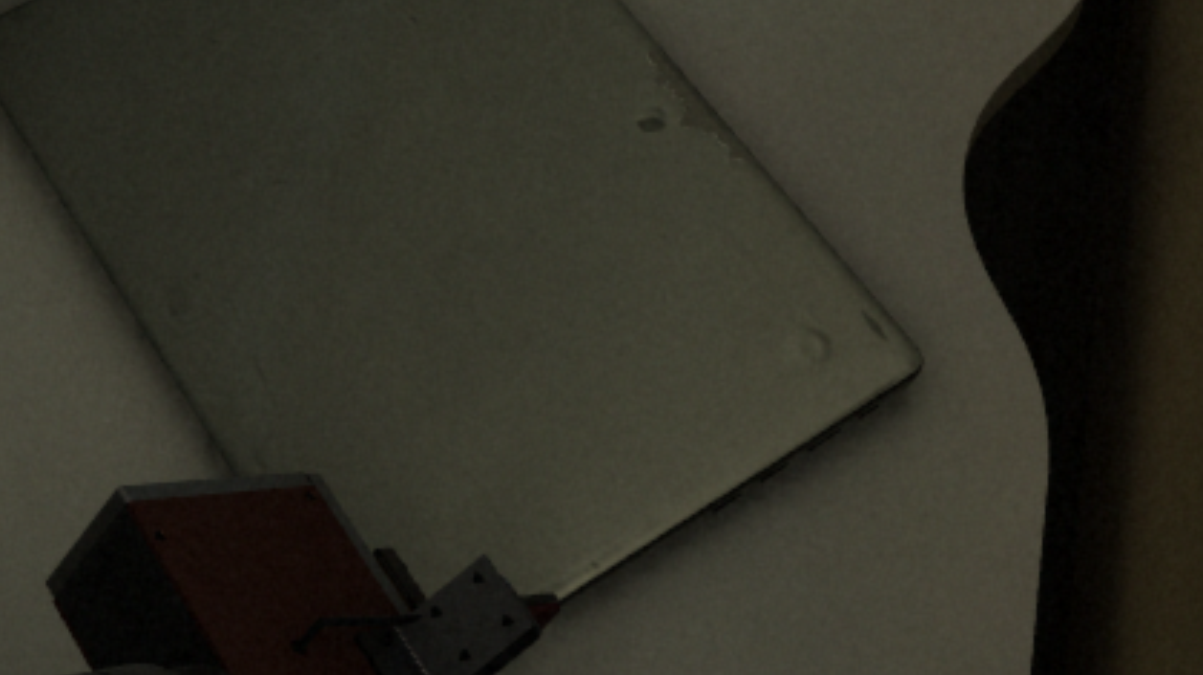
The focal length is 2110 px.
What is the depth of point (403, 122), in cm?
88.4
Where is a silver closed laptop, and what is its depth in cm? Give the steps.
Position in the image: (348, 271)
Opposite edges: (174, 378), (674, 60)
Size in the image = √((674 - 174)² + (378 - 60)²) = 593 px
True size ≈ 24.7 cm
Depth = focal length × true size / size in the image = 2110 × 24.7 / 593 = 87.9 cm
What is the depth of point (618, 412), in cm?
81.0
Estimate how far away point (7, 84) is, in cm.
90.2
